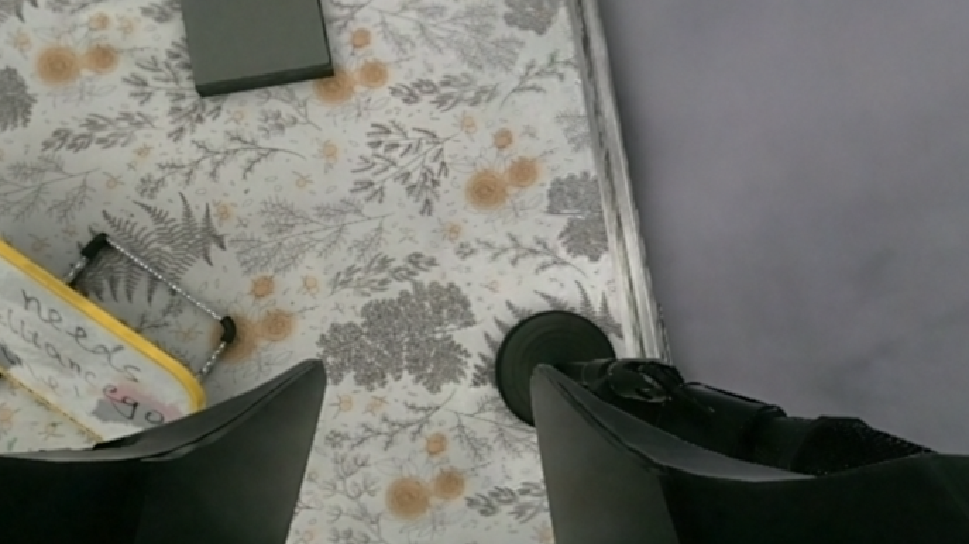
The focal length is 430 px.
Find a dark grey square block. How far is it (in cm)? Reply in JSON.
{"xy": [246, 21], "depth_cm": 40.8}
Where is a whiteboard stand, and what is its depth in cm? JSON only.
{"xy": [90, 252], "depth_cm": 39.6}
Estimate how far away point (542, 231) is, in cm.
42.3
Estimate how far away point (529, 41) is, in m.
0.435
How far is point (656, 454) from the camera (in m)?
0.074
